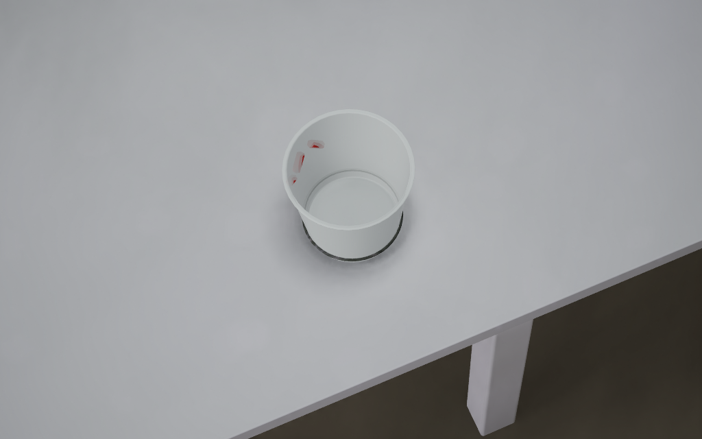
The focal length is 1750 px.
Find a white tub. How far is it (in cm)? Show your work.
Position in the image: (338, 204)
Opposite edges: (297, 209), (413, 154)
Size in the image = sqrt((413 - 297)**2 + (209 - 154)**2) = 128 px
Actual size ~ 11.4 cm
Depth = focal length * actual size / size in the image = 1750 * 11.4 / 128 = 155.9 cm
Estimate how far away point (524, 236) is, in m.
1.642
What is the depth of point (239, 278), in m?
1.635
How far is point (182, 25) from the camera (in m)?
1.742
